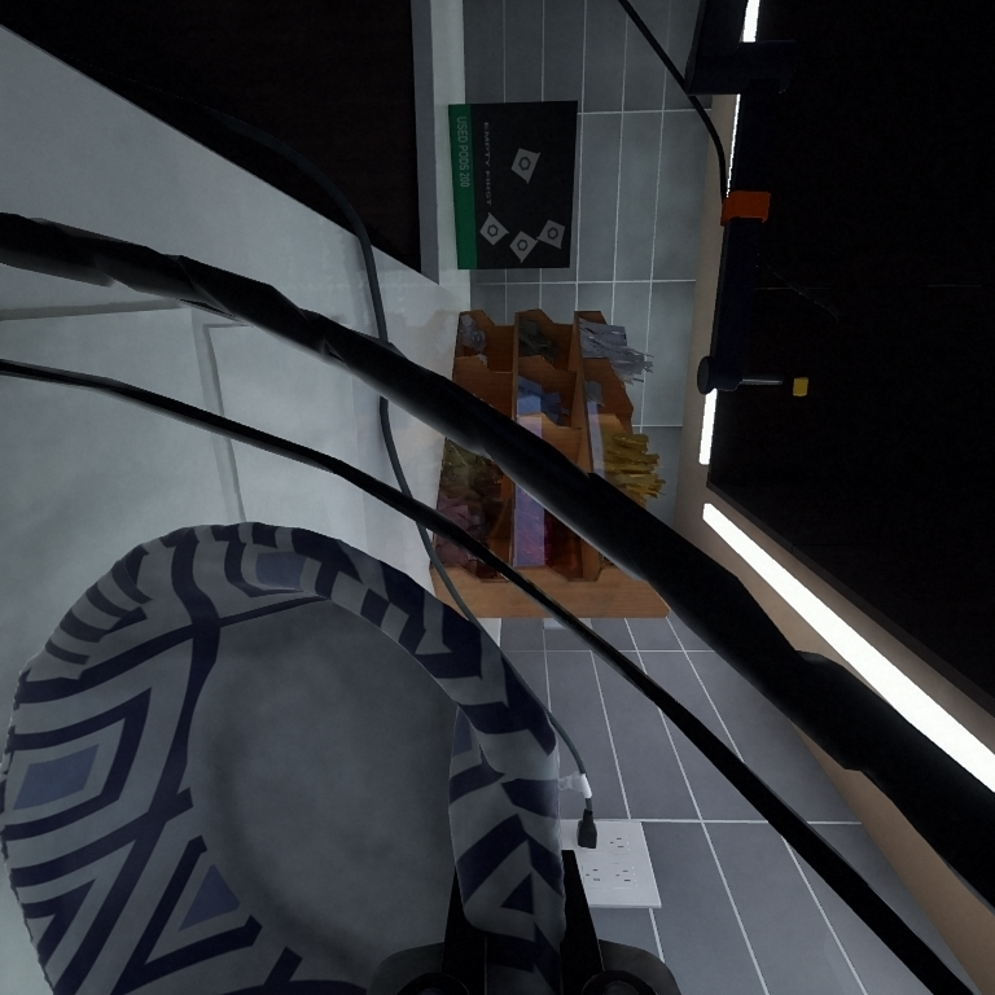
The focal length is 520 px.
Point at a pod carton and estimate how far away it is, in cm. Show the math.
Position in the image: (529, 228)
Edge pixels: (452, 187), (573, 183)
Size in pixels = sqrt((573 - 452)**2 + (187 - 183)**2) = 121 px
Real size ~ 25.3 cm
Depth = focal length * real size / size in pixels = 520 * 25.3 / 121 = 108.7 cm
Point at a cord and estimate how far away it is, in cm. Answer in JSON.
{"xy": [119, 80], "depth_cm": 38.4}
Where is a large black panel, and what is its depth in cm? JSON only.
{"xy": [863, 522], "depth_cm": 98.8}
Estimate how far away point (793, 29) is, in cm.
101.2
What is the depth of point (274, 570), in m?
0.10
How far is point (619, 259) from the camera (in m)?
1.45
